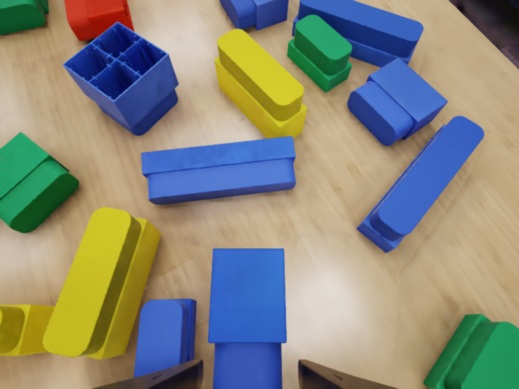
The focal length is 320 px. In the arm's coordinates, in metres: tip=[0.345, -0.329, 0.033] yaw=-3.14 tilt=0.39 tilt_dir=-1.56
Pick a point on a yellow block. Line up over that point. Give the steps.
Yellow block: at (98, 274)
Where the gripper would land: (251, 363)
Error right in the picture: about -0.098 m
Error up in the picture: about 0.049 m
Picture right, in the arm's axes = (cos(yaw), sin(yaw)) = (cos(-3.14), sin(-3.14)) = (-1.000, -0.002)
Picture up, in the arm's axes = (-sin(yaw), cos(yaw)) = (0.002, -1.000)
Move = error right * picture right + error up * picture up = -0.098 * (-1.000, -0.002) + 0.049 * (0.002, -1.000) = (0.098, -0.049) m
Target = tip + move = (0.345, -0.329) + (0.098, -0.049) = (0.443, -0.378) m
Distance to move = sqrt(0.098^2 + (-0.049)^2) = 0.110 m
Lined up to begin with (within 0.02 m)? 0.110 >= 0.02, so no
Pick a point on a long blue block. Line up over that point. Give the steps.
Long blue block: at (187, 179)
Where the gripper would land: (251, 363)
Error right in the picture: about -0.055 m
Error up in the picture: about 0.129 m
Picture right, in the arm's axes = (cos(yaw), sin(yaw)) = (cos(-3.14), sin(-3.14)) = (-1.000, -0.002)
Picture up, in the arm's axes = (-sin(yaw), cos(yaw)) = (0.002, -1.000)
Move = error right * picture right + error up * picture up = -0.055 * (-1.000, -0.002) + 0.129 * (0.002, -1.000) = (0.055, -0.129) m
Target = tip + move = (0.345, -0.329) + (0.055, -0.129) = (0.400, -0.458) m
Distance to move = sqrt(0.055^2 + (-0.129)^2) = 0.140 m
Lined up to begin with (within 0.02 m)? 0.140 >= 0.02, so no
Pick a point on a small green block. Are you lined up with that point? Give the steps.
Small green block: at (321, 60)
Where the gripper would land: (251, 363)
Error right in the picture: about 0.063 m
Error up in the picture: about 0.253 m
Picture right, in the arm's axes = (cos(yaw), sin(yaw)) = (cos(-3.14), sin(-3.14)) = (-1.000, -0.002)
Picture up, in the arm's axes = (-sin(yaw), cos(yaw)) = (0.002, -1.000)
Move = error right * picture right + error up * picture up = 0.063 * (-1.000, -0.002) + 0.253 * (0.002, -1.000) = (-0.062, -0.253) m
Target = tip + move = (0.345, -0.329) + (-0.062, -0.253) = (0.283, -0.582) m
Distance to move = sqrt((-0.062)^2 + (-0.253)^2) = 0.260 m
Lined up (within 0.02 m)? 0.260 >= 0.02, so no
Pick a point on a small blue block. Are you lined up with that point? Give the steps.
Small blue block: at (384, 105)
Where the gripper would land: (251, 363)
Error right in the picture: about 0.116 m
Error up in the picture: about 0.201 m
Picture right, in the arm's axes = (cos(yaw), sin(yaw)) = (cos(-3.14), sin(-3.14)) = (-1.000, -0.002)
Picture up, in the arm's axes = (-sin(yaw), cos(yaw)) = (0.002, -1.000)
Move = error right * picture right + error up * picture up = 0.116 * (-1.000, -0.002) + 0.201 * (0.002, -1.000) = (-0.116, -0.201) m
Target = tip + move = (0.345, -0.329) + (-0.116, -0.201) = (0.229, -0.530) m
Distance to move = sqrt((-0.116)^2 + (-0.201)^2) = 0.232 m
Lined up (within 0.02 m)? 0.232 >= 0.02, so no
